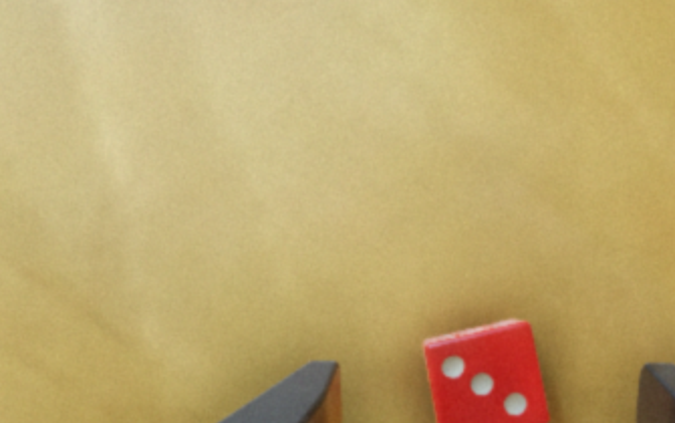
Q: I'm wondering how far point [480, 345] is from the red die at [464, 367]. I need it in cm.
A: approximately 0.4 cm
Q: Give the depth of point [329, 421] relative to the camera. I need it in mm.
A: approximately 96 mm
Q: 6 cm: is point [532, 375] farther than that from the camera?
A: yep
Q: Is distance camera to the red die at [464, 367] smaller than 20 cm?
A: yep
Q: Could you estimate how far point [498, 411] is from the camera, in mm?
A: approximately 104 mm
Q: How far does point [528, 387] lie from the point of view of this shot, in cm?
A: approximately 10.4 cm
